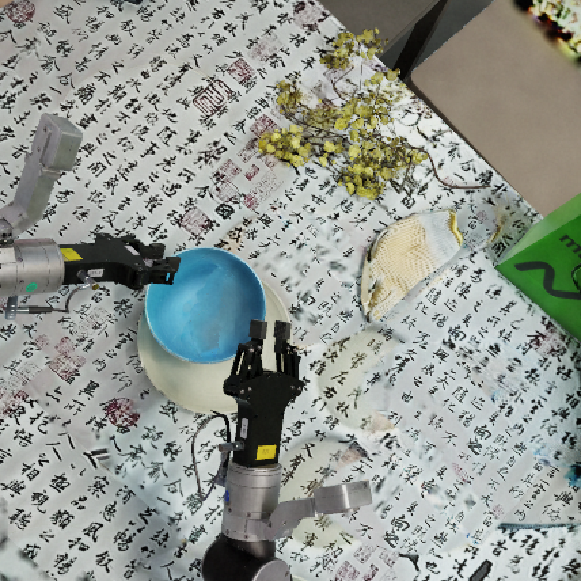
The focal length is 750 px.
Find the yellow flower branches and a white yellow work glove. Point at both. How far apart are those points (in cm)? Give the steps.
Yellow flower branches: pixel (283, 98), depth: about 108.6 cm
White yellow work glove: pixel (405, 243), depth: about 107.9 cm
Difference across the image: about 27.3 cm
Depth difference = 108.6 - 107.9 = 0.7 cm
Distance = sqrt(difference across the image^2 + depth difference^2) = sqrt(27.3^2 + 0.7^2) = 27.3 cm
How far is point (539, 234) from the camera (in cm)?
102.2
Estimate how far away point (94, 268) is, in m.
0.802
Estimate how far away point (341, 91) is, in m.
1.087
